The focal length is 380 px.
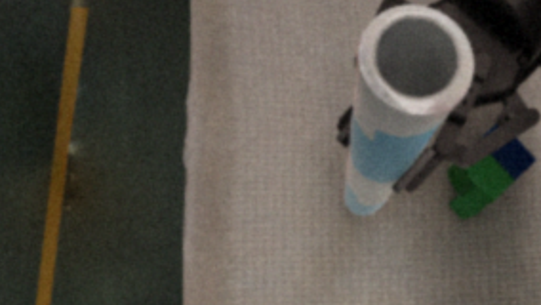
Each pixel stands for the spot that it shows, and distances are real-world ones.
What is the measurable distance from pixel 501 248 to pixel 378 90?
1.291 feet

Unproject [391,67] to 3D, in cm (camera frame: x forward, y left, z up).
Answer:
(18.8, -6.1, 4.1)

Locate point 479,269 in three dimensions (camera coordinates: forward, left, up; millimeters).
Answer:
(411, -261, -145)

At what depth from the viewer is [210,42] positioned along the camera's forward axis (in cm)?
56.6

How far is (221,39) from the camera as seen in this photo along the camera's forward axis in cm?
56.5

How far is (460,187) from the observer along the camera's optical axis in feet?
1.41

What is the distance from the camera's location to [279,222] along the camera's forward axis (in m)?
0.48

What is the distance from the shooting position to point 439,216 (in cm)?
44.1

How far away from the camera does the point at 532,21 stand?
216 millimetres

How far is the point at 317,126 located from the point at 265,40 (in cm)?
13.4

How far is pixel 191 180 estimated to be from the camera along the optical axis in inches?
20.32

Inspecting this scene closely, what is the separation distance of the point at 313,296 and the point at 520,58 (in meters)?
0.34

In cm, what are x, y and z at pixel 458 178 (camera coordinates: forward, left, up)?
(42.3, -22.9, -2.9)

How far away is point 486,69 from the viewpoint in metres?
0.23

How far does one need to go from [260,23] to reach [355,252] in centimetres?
32.7

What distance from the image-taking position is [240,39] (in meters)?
0.56
